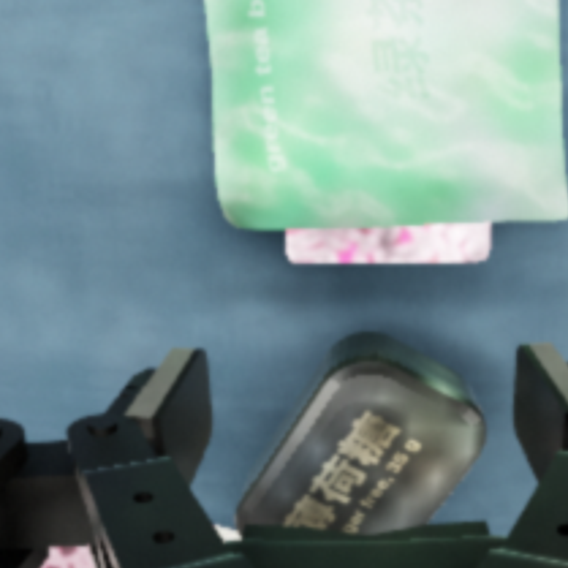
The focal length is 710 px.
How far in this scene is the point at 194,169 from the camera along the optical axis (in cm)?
19.6

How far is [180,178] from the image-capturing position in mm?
197

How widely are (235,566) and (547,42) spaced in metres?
0.157

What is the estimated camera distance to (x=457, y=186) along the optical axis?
0.185 meters

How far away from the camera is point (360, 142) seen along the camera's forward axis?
7.21 inches

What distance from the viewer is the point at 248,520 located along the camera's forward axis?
0.198 meters

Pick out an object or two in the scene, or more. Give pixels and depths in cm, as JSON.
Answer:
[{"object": "green packet", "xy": [376, 44], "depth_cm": 17.5}, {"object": "pink card", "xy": [392, 245], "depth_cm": 19.4}]

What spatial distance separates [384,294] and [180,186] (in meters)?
0.065

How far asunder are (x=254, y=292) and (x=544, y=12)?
0.369 feet

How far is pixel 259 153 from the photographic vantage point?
187 millimetres

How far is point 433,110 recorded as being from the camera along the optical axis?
0.179m

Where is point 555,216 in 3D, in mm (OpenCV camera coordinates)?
(74, -17, 185)

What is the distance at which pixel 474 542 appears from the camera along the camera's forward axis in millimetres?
82

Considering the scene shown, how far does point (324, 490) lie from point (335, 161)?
0.090 m

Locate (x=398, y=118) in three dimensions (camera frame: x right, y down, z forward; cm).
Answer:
(3.0, -4.3, 18.0)
